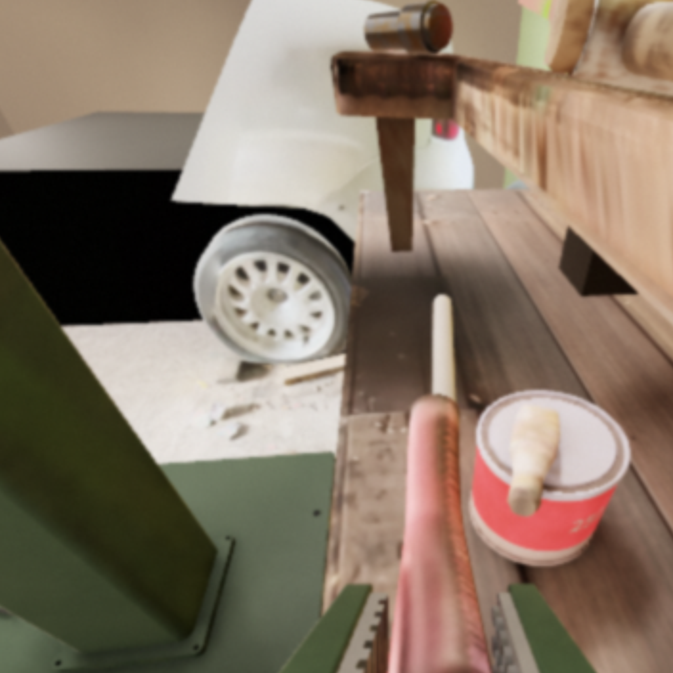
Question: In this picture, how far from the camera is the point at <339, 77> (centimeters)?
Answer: 48.1 centimeters.

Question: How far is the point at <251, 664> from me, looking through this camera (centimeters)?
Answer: 47.8 centimeters.

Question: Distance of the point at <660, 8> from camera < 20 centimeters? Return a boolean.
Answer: False

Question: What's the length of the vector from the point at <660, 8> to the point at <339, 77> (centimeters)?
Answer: 29.6 centimeters.

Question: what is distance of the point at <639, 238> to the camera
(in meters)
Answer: 0.131 meters.

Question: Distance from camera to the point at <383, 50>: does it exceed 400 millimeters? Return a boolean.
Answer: True

